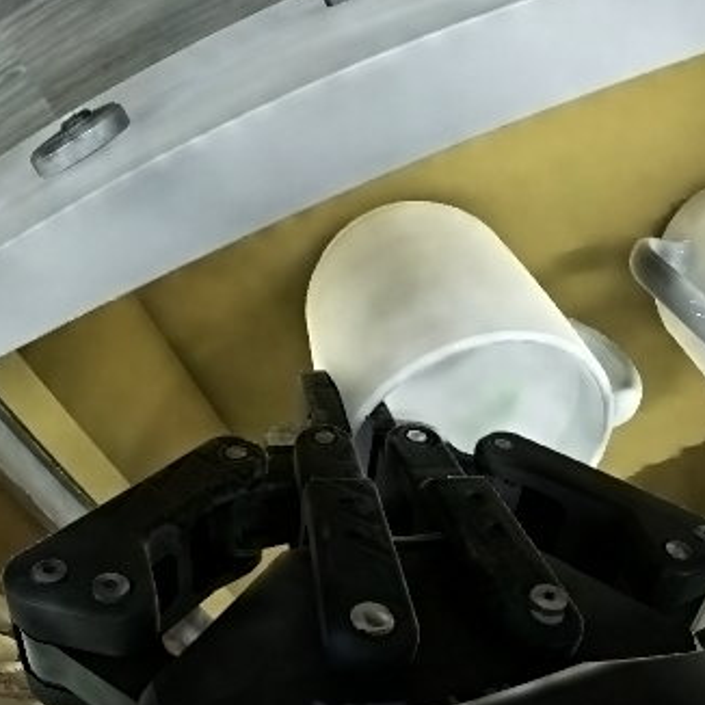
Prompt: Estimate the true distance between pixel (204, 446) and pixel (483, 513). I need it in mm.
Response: 55

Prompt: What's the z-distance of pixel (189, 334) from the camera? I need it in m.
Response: 0.23

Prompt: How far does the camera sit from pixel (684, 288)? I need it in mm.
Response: 181

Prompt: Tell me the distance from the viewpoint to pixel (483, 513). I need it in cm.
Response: 10

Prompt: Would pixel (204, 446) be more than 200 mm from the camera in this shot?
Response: no

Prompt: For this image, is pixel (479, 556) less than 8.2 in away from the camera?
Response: yes

